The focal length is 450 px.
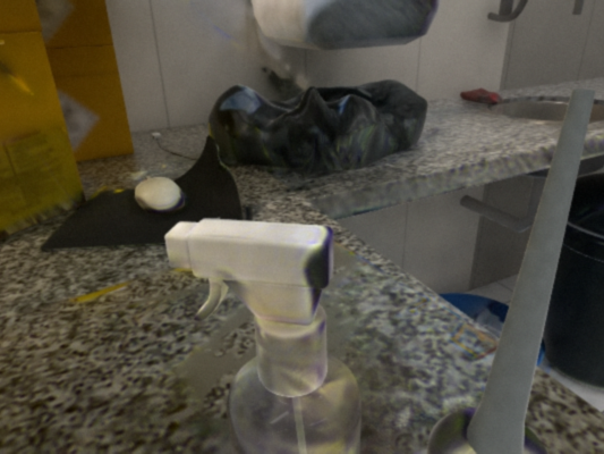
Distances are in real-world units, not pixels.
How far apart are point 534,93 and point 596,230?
0.474 meters

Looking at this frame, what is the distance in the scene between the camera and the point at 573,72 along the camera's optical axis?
1.461m

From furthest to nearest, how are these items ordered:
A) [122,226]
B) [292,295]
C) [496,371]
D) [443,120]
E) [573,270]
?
1. [573,270]
2. [443,120]
3. [122,226]
4. [292,295]
5. [496,371]

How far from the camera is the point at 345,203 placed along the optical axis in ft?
1.984

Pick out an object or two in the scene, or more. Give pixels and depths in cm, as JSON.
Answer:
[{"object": "red cloth", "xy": [482, 95], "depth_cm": 118.0}, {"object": "crumpled black plastic bag", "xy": [239, 118], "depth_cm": 67.8}, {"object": "white computer mouse", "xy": [163, 188], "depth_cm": 53.7}]

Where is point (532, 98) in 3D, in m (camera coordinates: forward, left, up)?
(1.253, -0.636, 0.356)

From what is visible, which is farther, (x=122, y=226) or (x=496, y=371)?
(x=122, y=226)

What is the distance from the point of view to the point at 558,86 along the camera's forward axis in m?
1.385

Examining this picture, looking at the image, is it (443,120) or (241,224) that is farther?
(443,120)

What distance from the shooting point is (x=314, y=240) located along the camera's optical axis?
0.540 ft

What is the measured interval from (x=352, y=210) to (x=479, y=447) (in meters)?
0.531

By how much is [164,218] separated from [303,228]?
38.7 centimetres

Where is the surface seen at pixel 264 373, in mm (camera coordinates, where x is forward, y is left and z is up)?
(190, 16, -62)

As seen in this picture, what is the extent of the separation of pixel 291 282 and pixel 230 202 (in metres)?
0.358

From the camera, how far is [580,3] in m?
1.008

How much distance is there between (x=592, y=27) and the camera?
1.422 meters

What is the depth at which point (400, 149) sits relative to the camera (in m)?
0.796

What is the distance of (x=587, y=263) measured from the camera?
107.6cm
